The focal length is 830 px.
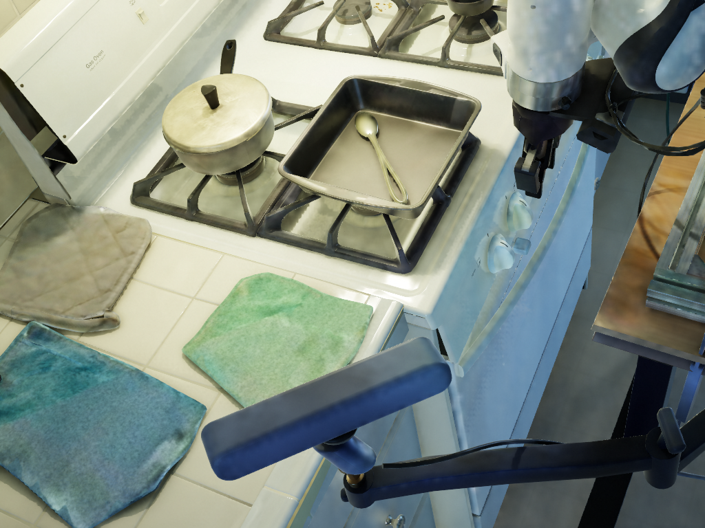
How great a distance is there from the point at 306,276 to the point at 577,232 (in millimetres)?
826

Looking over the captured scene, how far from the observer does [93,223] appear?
1181mm

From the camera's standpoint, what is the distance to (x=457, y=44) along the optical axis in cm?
137.7

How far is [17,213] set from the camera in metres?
1.24

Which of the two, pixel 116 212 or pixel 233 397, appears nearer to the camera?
pixel 233 397

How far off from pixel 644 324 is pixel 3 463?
786mm

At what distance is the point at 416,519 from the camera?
140.0cm

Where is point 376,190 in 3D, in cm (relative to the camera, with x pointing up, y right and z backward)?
(9.9, 3.2, -112.4)

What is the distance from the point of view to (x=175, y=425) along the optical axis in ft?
3.14

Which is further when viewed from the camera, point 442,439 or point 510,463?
point 442,439

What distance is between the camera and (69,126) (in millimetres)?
1121

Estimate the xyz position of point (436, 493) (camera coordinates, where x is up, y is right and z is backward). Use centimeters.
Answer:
(-39.9, 14.5, -143.8)

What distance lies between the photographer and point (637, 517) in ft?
5.66

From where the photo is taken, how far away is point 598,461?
24.01 inches

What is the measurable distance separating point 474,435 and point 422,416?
12.2cm

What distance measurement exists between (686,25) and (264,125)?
592 millimetres
